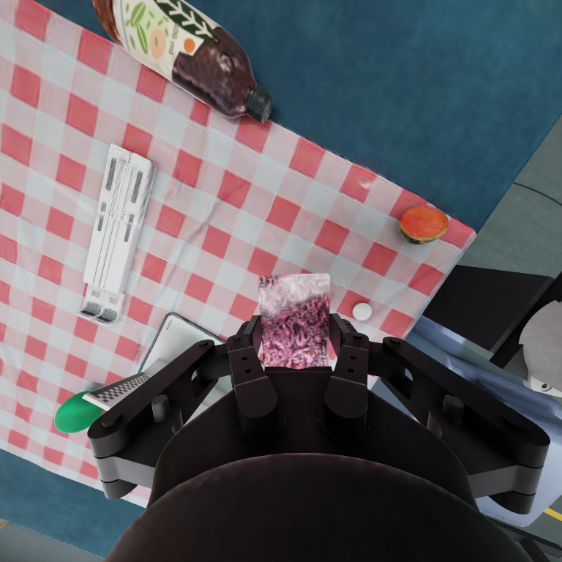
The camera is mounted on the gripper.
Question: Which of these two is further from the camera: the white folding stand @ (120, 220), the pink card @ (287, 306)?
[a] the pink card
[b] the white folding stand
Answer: [b]

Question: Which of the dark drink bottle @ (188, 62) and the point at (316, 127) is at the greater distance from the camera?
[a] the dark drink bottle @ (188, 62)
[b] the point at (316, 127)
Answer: [b]

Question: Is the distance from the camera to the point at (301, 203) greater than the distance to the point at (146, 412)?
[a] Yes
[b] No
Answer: [a]

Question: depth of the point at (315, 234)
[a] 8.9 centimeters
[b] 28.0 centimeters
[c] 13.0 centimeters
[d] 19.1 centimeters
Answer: [b]

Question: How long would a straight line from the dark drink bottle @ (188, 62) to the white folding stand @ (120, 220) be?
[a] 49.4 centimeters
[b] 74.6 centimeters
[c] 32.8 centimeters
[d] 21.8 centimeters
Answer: [d]

